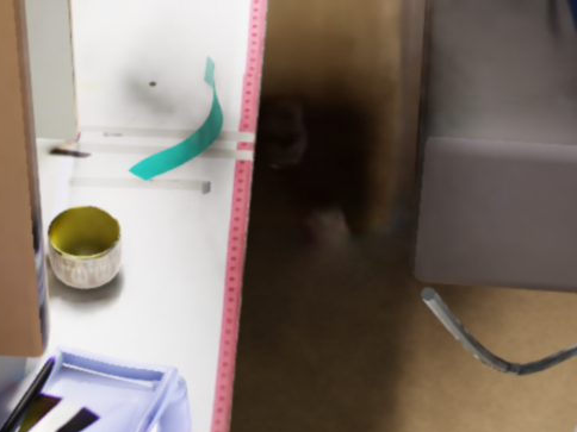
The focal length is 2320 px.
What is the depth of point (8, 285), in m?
1.56
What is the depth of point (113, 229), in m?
1.68
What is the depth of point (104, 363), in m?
1.49
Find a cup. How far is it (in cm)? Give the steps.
Position in the image: (99, 239)
Edges: (85, 206), (85, 287)
Size in the image = 287 − 206 = 81 px
Real size ≈ 6.1 cm
Distance = focal length × real size ÷ size in the image = 2320 × 6.1 ÷ 81 = 174.7 cm
